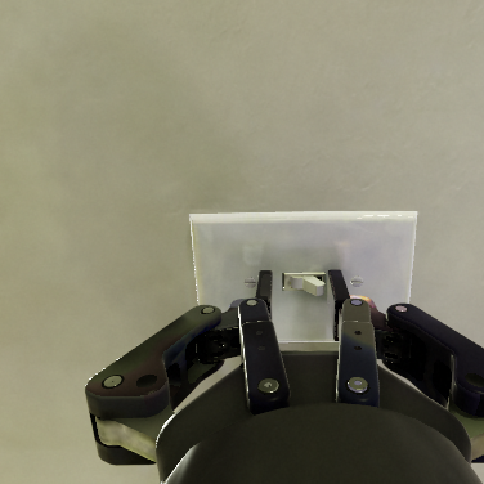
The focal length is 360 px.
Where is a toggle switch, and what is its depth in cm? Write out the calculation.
Location: (312, 281)
Edge pixels: (289, 277), (324, 289)
Span in pixels = sqrt((324 - 289)^2 + (289 - 277)^2) = 37 px
Actual span ≈ 2.2 cm
Depth = focal length * actual span / span in pixels = 360 * 2.2 / 37 = 21.4 cm
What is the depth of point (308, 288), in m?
0.198
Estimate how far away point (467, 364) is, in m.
0.114
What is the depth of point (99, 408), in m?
0.102
